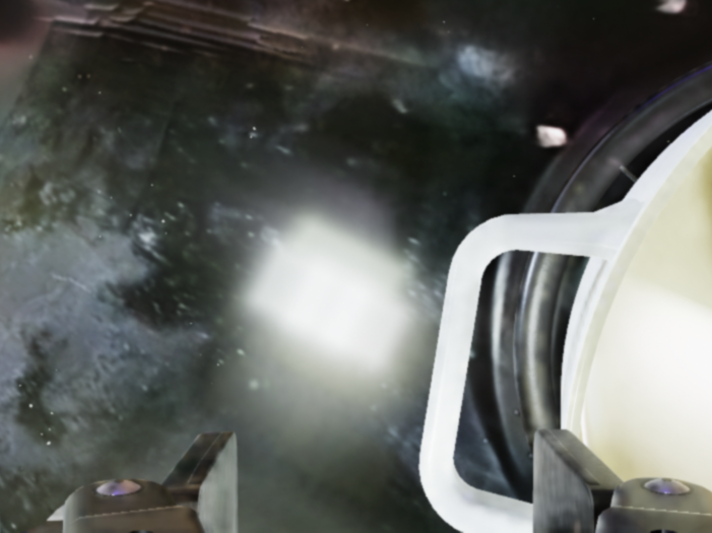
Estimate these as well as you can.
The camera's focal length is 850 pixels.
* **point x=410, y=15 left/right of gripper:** right
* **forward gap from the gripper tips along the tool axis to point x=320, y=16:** 0.17 metres
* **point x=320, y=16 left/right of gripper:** left
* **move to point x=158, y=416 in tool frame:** 0.08 metres left, 0.03 metres down and 0.19 metres forward
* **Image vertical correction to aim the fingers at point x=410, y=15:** up
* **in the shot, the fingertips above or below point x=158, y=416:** below
